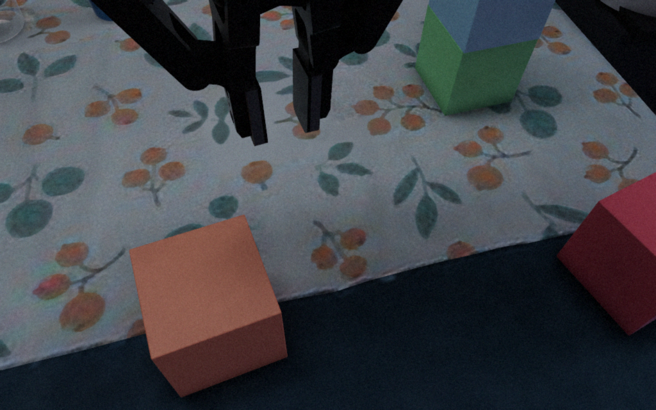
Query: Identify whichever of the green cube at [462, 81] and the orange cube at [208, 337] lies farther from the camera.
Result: green cube
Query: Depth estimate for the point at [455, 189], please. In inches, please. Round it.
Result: 16
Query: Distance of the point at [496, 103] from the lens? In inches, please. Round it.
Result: 19
